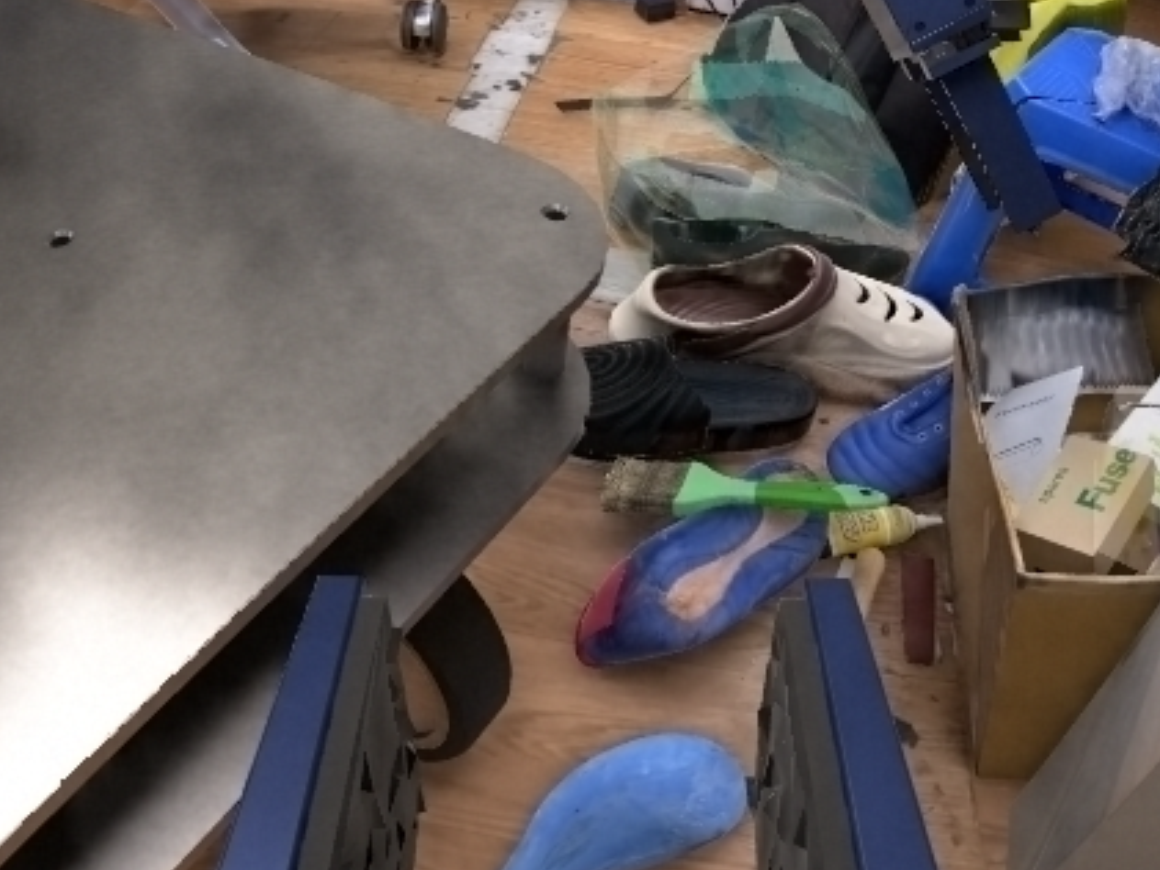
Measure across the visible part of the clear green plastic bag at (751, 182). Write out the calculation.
Actual span ≈ 27.5 cm
Edges: (617, 243), (879, 126)
Span in pixels = √((879 - 617)² + (243 - 126)²) = 287 px
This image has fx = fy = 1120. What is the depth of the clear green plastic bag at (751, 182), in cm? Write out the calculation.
Depth = focal length · actual span / span in pixels = 1120 · 27.5 / 287 = 107.3 cm
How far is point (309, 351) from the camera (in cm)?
38.0
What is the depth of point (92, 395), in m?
0.352
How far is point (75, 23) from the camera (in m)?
0.572
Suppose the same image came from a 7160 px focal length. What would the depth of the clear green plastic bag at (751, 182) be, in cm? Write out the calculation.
Depth = focal length · actual span / span in pixels = 7160 · 27.5 / 287 = 686.1 cm
